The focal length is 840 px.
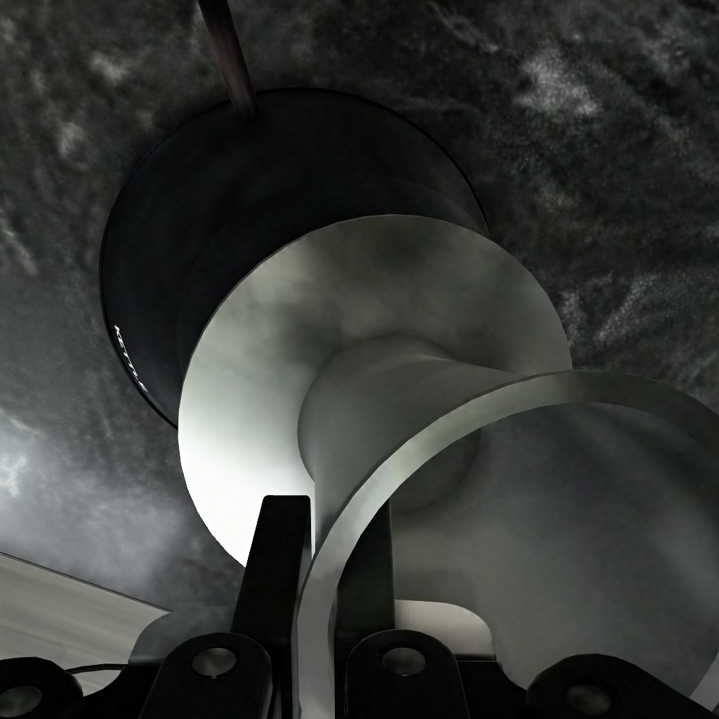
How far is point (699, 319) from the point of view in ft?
1.326

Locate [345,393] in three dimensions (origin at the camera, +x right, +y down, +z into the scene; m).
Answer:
(-0.003, 0.007, 0.161)

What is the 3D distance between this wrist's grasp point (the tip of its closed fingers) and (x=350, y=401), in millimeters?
30

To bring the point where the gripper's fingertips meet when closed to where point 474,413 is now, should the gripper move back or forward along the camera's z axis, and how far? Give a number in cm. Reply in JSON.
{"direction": "back", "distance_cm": 3.0}

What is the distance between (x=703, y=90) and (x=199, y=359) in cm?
29.5

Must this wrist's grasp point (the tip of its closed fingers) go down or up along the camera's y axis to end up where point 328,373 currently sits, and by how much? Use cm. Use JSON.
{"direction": "up", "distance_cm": 2.8}

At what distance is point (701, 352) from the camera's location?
1.344 feet

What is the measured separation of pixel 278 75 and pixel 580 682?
0.934 feet

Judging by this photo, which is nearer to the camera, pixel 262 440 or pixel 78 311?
pixel 262 440

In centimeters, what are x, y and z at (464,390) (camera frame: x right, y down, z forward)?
(1.5, 0.4, 12.1)

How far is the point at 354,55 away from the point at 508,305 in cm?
18.3

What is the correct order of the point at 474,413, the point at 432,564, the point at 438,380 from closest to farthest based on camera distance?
the point at 474,413
the point at 438,380
the point at 432,564

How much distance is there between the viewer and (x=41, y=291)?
328mm

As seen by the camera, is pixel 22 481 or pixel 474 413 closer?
pixel 474 413

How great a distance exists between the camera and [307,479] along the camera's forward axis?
184 mm

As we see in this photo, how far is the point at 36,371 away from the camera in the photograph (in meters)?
0.336

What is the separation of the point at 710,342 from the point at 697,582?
30.5 centimetres

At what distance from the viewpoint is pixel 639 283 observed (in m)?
0.390

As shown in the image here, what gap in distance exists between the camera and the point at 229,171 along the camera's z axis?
0.861ft

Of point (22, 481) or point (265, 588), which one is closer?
point (265, 588)

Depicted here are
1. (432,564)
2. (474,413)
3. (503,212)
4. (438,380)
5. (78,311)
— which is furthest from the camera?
(503,212)

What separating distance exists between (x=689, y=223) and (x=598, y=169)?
0.180 ft

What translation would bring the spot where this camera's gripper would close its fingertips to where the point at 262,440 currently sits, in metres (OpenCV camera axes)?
(-0.016, -0.014, 0.045)

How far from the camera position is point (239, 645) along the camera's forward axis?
0.091 metres

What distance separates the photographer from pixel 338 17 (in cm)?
32.4

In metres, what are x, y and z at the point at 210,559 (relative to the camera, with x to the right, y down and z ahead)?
(-0.067, 0.090, 0.379)

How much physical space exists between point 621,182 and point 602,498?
257 millimetres
